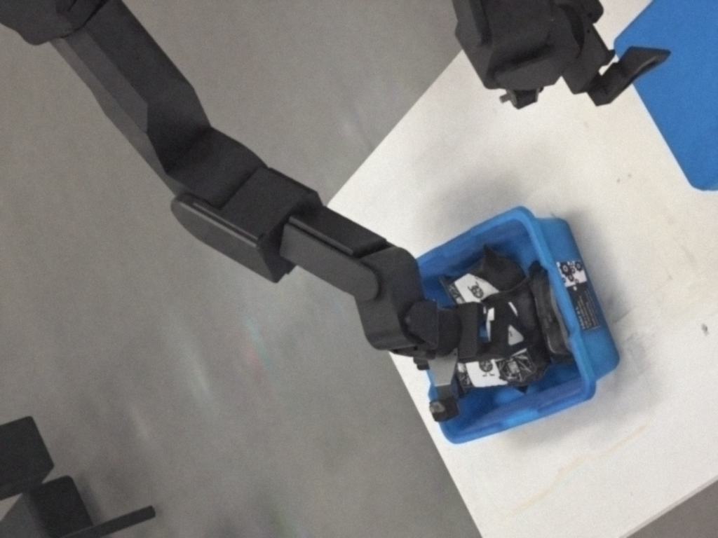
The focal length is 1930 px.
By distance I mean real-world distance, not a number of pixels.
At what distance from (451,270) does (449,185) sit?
0.112 meters

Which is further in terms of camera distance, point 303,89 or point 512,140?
point 303,89

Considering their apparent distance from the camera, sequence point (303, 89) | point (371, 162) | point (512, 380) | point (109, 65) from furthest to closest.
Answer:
point (303, 89) → point (371, 162) → point (512, 380) → point (109, 65)

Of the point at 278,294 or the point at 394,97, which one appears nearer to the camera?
the point at 394,97

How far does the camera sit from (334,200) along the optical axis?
267.9 centimetres

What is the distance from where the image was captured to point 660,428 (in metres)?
2.253

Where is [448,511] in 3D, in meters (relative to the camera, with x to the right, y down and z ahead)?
(0.185, 0.503, 3.992)

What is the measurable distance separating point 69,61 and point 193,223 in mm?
248

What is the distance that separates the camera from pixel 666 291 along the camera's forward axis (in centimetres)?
218.8

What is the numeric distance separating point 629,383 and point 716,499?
3.679ft

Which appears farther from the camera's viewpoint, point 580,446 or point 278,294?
point 278,294

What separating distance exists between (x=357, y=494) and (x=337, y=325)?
1.288 feet

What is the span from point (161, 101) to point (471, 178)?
41.4 centimetres

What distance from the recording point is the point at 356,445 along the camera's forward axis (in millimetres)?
4214

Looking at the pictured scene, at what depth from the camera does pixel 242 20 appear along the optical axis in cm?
416.5

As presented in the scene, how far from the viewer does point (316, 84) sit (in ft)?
13.111

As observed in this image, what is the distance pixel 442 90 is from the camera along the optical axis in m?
2.425

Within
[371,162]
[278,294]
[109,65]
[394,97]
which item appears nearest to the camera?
[109,65]

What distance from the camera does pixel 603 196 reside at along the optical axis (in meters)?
2.234

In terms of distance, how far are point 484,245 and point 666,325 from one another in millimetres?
279

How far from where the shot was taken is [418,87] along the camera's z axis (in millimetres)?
3720

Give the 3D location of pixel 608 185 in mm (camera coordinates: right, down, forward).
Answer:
(288, -96, 2221)

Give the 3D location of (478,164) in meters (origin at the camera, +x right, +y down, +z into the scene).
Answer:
(0.149, -0.130, 2.404)
